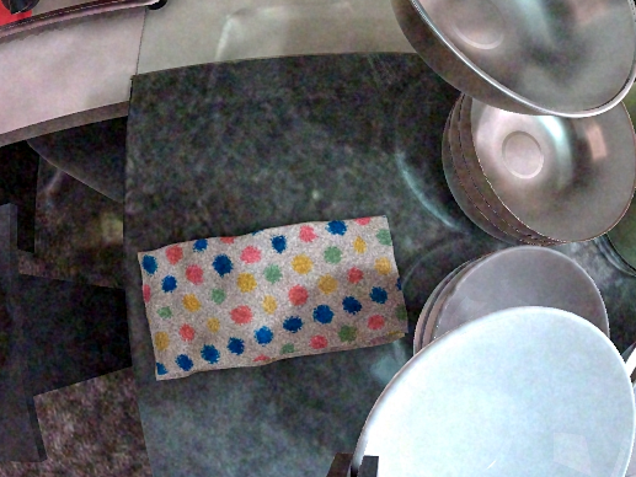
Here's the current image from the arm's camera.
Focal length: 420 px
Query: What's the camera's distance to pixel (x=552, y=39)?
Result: roughly 209 millimeters
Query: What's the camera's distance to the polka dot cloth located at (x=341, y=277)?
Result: roughly 311 millimeters
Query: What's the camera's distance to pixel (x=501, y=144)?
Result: roughly 301 millimeters
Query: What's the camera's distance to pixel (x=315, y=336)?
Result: roughly 307 millimeters
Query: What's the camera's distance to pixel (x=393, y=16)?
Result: roughly 371 millimeters
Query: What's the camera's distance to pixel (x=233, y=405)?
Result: roughly 301 millimeters
